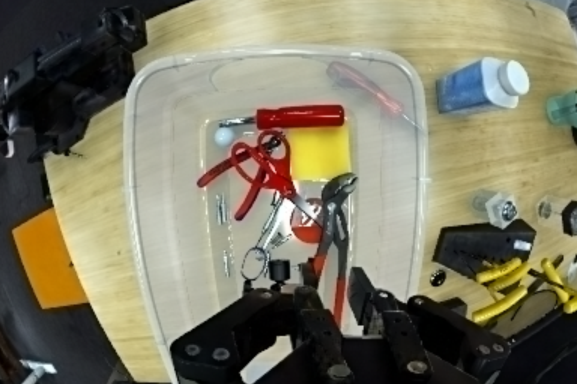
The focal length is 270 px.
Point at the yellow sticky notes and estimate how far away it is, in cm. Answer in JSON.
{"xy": [316, 162], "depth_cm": 33.1}
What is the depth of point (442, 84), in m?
0.300
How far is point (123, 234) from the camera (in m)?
0.364
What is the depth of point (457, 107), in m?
0.280
